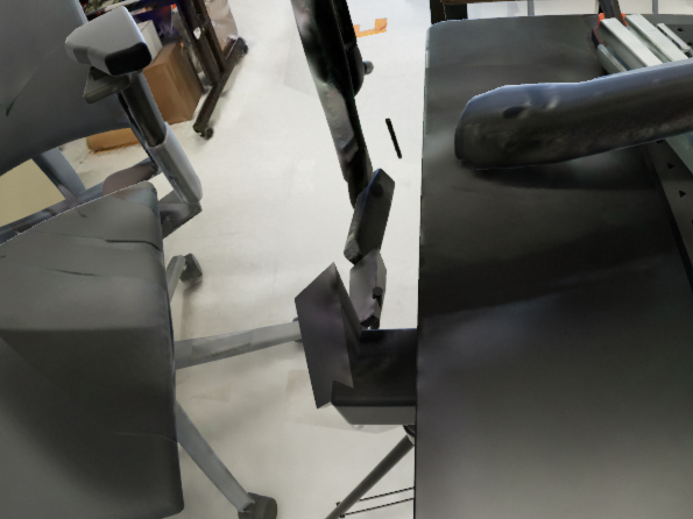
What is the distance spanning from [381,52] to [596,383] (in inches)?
66.63

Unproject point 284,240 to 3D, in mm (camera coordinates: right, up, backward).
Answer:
(-155, 46, -1309)

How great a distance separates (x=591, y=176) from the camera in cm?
31.6

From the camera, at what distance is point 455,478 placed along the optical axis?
0.763 ft

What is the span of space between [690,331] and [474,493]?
0.474 ft

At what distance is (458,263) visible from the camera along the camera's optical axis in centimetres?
30.3

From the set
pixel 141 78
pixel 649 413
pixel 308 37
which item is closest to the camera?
pixel 649 413

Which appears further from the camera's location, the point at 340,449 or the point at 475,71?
the point at 340,449

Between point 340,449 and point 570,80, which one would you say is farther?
point 340,449

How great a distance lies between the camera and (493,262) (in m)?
0.298

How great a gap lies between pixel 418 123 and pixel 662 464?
1.349 m

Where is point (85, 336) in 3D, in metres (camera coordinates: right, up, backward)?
(-0.329, -0.103, -0.603)

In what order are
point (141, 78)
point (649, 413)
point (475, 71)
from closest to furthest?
point (649, 413)
point (475, 71)
point (141, 78)

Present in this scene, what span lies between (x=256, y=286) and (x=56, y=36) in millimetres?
752

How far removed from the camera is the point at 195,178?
0.776m

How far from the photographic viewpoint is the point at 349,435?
975 millimetres

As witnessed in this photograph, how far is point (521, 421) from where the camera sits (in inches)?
9.46

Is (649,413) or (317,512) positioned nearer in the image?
(649,413)

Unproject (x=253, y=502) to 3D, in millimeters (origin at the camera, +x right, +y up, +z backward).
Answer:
(-178, -432, -864)

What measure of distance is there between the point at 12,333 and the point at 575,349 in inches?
28.07

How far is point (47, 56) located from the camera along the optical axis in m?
0.634

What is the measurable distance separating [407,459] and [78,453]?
1.950ft

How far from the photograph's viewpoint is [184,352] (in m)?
0.965
